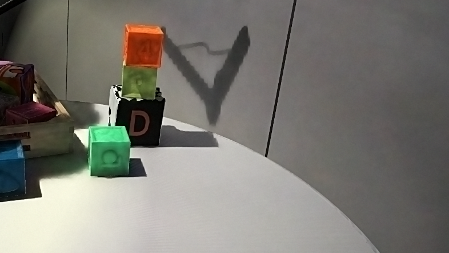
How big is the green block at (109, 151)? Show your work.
True size ≈ 7.4 cm
Endpoints: (109, 125), (109, 175)
Size in pixels = 175 − 125 = 50 px
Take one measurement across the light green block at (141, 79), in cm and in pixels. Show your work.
True size ≈ 5.3 cm
Endpoints: (122, 78), (156, 81)
Size in pixels = √((156 − 122)² + (81 − 78)²) = 34 px
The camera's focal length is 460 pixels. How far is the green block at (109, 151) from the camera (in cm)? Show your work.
Distance from the camera = focal length × true size ÷ size in pixels = 460 × 7.4 ÷ 50 = 68.1 cm
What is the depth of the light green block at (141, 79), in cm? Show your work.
Distance from the camera = focal length × true size ÷ size in pixels = 460 × 5.3 ÷ 34 = 71.7 cm
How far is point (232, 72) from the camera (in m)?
1.288
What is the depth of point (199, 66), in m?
1.421
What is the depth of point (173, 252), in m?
0.512
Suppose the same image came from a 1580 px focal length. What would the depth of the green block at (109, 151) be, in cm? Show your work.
Distance from the camera = focal length × true size ÷ size in pixels = 1580 × 7.4 ÷ 50 = 233.8 cm
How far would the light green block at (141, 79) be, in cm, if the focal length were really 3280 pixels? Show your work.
Distance from the camera = focal length × true size ÷ size in pixels = 3280 × 5.3 ÷ 34 = 511.3 cm
